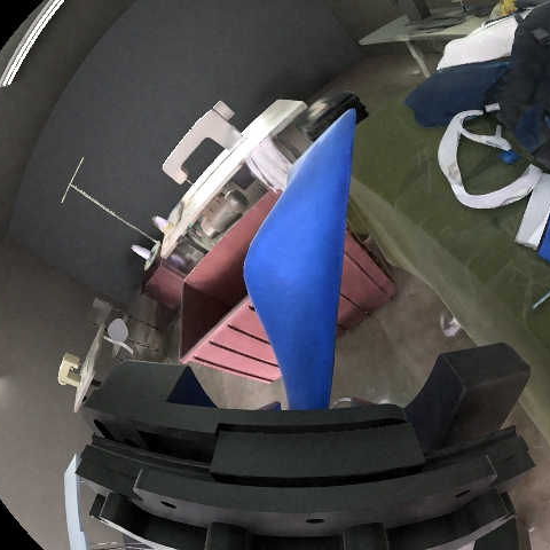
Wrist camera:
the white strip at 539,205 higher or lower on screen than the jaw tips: higher
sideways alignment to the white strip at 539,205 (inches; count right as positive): +10.9
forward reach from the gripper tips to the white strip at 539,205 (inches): 5.2
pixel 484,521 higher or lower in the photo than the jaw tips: lower
